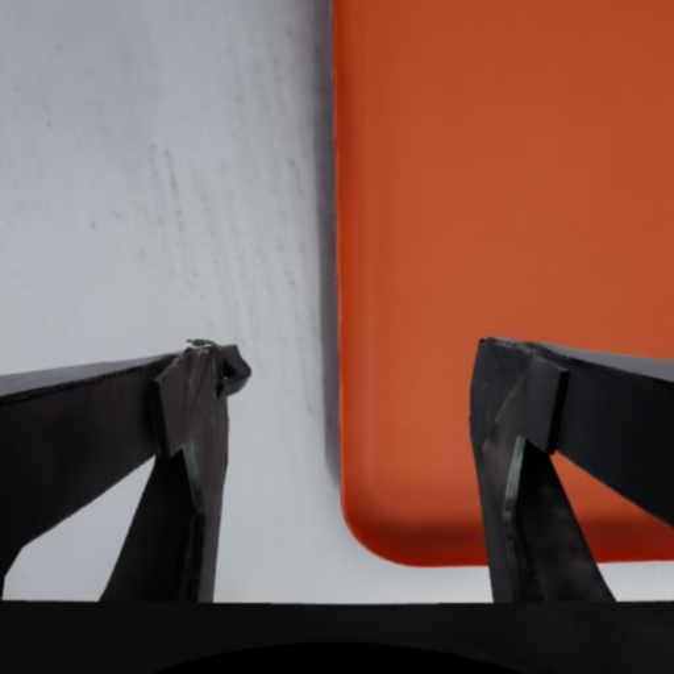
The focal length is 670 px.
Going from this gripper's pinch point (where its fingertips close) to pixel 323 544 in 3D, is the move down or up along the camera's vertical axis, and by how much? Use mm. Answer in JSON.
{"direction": "down", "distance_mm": 55}

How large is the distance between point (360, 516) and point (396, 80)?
11.5 cm

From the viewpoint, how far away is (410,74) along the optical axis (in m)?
0.14

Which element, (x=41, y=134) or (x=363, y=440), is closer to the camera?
(x=41, y=134)

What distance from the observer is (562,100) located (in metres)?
0.15

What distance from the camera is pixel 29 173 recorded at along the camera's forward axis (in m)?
0.15

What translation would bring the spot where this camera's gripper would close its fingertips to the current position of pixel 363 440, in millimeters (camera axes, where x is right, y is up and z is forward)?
(4, -22, 83)

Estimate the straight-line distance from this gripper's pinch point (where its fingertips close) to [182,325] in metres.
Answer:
0.08

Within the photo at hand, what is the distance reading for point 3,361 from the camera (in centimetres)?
17.1

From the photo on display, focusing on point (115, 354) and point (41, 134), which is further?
point (115, 354)

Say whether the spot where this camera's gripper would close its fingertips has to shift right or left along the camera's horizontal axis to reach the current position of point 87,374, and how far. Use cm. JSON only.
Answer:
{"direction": "left", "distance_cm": 2.4}

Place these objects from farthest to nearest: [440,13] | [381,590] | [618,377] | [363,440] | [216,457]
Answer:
[381,590] → [363,440] → [440,13] → [216,457] → [618,377]

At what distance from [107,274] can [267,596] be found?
0.11 m

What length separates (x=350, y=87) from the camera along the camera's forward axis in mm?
143

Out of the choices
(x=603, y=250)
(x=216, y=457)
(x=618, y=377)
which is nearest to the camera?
(x=618, y=377)

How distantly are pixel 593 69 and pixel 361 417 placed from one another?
0.326 feet

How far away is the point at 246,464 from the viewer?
0.612ft

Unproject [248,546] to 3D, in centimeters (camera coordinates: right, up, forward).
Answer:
(-2.6, -6.2, 19.9)

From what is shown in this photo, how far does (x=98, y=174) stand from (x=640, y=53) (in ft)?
0.40

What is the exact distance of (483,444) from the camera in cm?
9.2

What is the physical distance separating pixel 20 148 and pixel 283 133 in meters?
0.06

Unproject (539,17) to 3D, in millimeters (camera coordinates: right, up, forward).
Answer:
(42, 67, 140)

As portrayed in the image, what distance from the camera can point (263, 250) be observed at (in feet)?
0.53

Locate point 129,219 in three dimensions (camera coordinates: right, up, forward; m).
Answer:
(-0.048, 0.027, 0.156)

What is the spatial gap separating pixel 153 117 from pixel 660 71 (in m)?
0.11

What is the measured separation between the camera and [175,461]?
87mm

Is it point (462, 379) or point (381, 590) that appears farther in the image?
point (381, 590)
